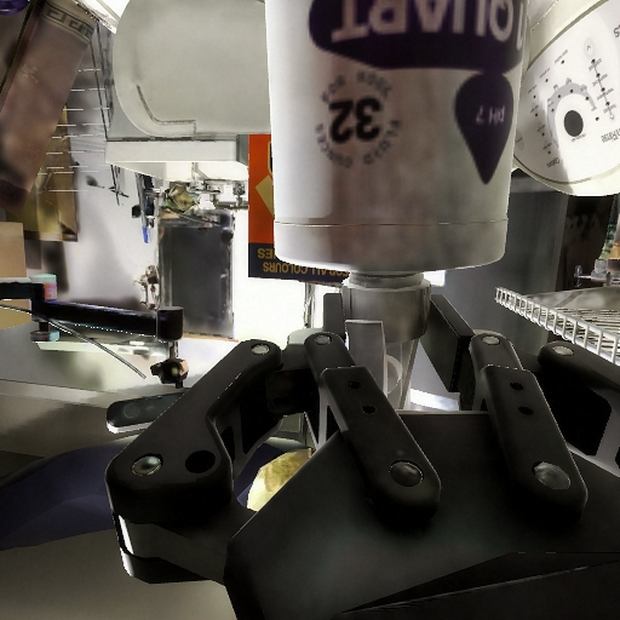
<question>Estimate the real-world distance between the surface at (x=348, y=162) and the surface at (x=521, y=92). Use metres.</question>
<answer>0.49</answer>
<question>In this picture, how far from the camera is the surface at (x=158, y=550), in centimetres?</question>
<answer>8</answer>
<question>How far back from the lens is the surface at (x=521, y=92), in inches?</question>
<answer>19</answer>
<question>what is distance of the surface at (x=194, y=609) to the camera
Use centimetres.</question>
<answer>168</answer>
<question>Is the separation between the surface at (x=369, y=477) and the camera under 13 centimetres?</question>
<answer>yes</answer>
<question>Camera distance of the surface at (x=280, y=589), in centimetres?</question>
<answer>6</answer>
